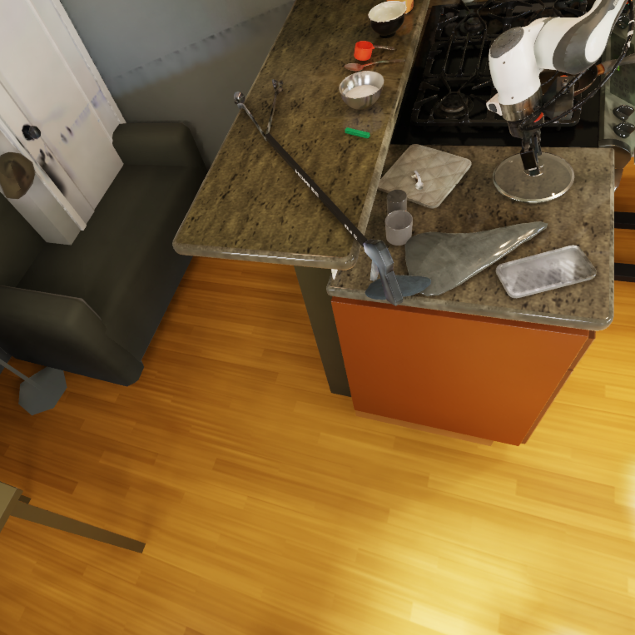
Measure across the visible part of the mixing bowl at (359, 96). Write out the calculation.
Physical span ≈ 12.6 cm
Edge pixels: (346, 103), (377, 72)
Apparent span = √((377 - 346)² + (103 - 72)²) = 44 px
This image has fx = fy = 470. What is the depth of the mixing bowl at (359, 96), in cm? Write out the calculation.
Depth = focal length · physical span / apparent span = 470 · 12.6 / 44 = 134.6 cm
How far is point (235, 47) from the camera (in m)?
1.993
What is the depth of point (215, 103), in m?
2.277
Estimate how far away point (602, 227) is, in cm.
114.0
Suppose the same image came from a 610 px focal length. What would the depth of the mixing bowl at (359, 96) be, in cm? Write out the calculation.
Depth = focal length · physical span / apparent span = 610 · 12.6 / 44 = 174.7 cm
